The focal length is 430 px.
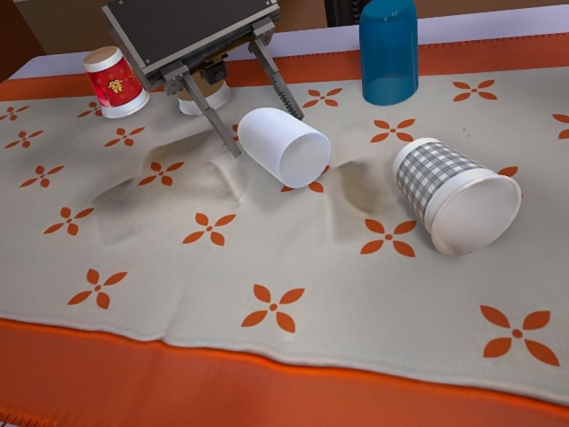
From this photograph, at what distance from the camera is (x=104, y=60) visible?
1.958ft

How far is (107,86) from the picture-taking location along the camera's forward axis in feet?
1.97

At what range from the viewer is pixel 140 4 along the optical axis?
42.2 cm

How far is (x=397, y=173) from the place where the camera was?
38.0 cm

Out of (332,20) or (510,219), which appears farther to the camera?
(332,20)

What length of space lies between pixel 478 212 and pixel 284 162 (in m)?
0.21

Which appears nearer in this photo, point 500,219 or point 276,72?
point 500,219

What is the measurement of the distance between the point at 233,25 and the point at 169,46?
69 mm

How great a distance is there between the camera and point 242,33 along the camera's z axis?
1.479 ft

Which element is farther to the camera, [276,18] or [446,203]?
[276,18]

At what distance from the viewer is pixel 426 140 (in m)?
0.38

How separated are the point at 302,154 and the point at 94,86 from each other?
0.33m

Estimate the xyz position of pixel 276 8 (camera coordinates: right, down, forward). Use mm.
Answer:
(-8, -215, 454)

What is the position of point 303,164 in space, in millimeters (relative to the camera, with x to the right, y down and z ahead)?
(21, -53, 467)

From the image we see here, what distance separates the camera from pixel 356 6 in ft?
3.11

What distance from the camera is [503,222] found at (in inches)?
13.73

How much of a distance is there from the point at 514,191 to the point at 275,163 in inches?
8.05
